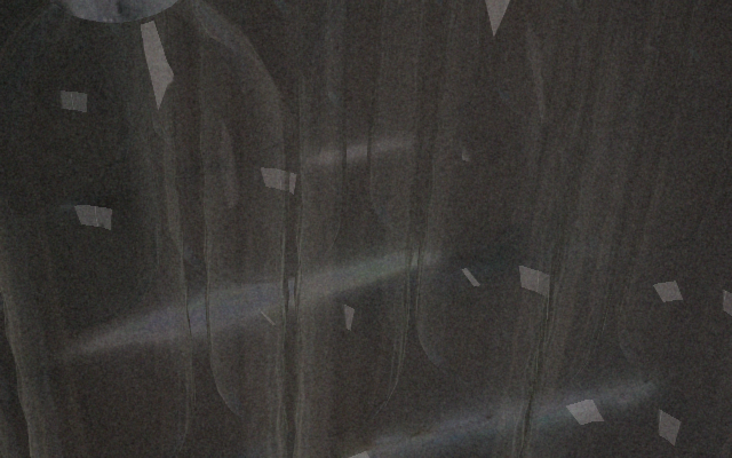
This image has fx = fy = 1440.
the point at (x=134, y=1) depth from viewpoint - 11.0 inches
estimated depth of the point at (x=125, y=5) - 11.0 inches
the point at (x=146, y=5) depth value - 11.1 inches
